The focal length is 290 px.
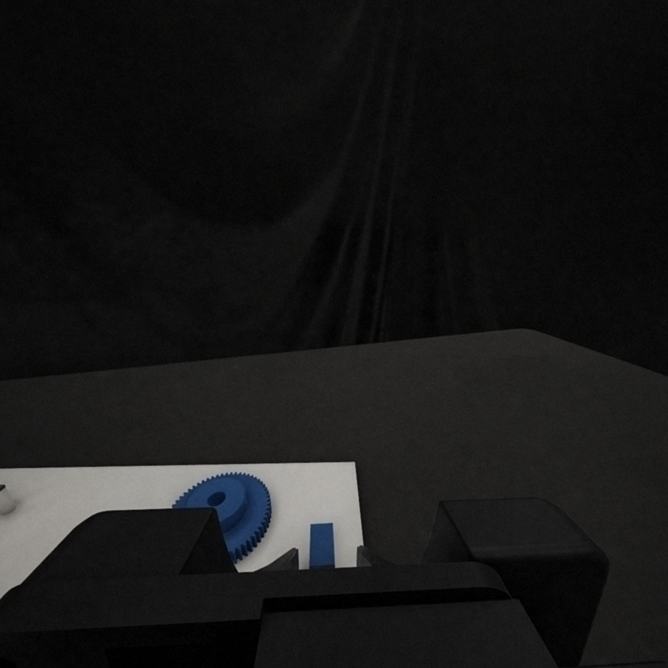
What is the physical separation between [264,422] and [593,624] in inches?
10.06

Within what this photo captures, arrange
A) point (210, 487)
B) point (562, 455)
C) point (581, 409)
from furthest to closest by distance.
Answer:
point (581, 409) > point (562, 455) > point (210, 487)

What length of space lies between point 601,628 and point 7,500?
1.130 feet

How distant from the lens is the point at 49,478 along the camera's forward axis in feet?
0.712

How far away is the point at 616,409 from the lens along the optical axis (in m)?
0.304

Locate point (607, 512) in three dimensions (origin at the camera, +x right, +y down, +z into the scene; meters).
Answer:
(0.186, 0.124, 0.189)

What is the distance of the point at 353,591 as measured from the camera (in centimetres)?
3.1

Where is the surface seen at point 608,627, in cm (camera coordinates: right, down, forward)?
(13.2, 14.3, 13.0)

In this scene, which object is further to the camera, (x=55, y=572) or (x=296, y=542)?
(x=296, y=542)

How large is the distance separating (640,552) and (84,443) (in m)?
0.418

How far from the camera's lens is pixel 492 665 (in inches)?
1.02

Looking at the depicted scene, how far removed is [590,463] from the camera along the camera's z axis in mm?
231

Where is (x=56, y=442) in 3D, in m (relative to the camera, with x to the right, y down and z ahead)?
(-0.247, 0.102, 0.264)

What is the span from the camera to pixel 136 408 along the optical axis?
315mm

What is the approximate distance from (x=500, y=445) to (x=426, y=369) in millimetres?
157

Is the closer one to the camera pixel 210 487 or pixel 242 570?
pixel 242 570

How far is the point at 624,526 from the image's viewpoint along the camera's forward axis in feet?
0.586

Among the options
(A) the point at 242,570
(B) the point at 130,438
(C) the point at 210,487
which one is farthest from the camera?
(B) the point at 130,438

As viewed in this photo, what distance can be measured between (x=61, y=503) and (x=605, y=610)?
1.068 ft

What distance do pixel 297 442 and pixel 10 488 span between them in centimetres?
20.4

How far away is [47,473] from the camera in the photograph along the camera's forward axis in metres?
0.221

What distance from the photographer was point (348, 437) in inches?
10.46

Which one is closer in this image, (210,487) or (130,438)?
(210,487)
